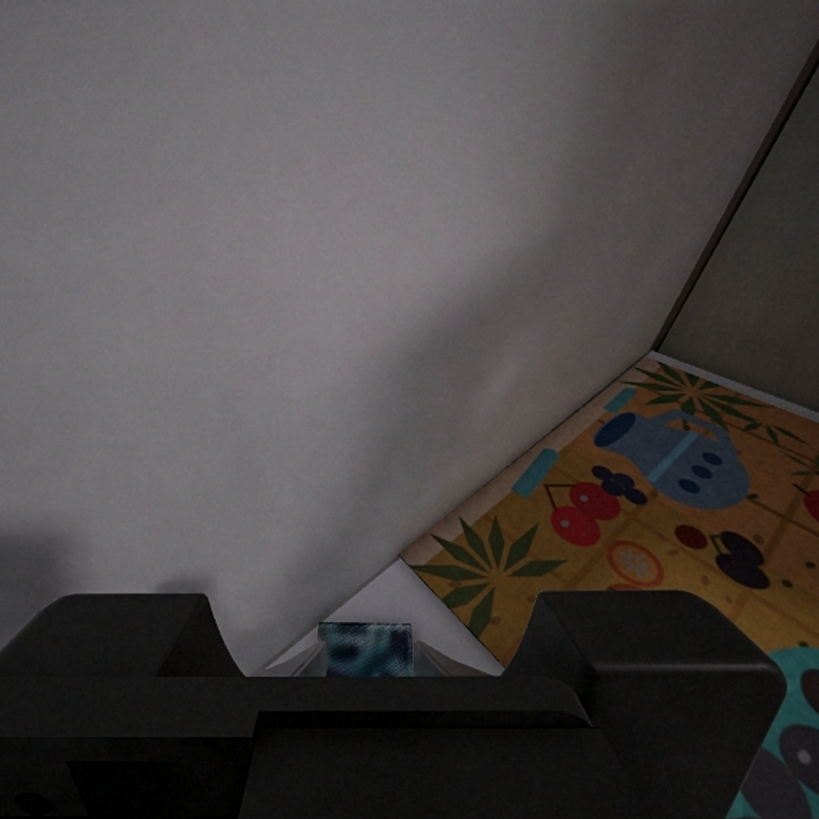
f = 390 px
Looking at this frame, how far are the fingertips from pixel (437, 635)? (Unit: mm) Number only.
64
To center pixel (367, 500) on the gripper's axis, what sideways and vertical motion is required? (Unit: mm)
left: 1; up: 38
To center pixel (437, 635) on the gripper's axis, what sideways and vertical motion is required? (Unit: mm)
right: 34; down: 38
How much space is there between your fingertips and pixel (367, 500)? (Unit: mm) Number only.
56
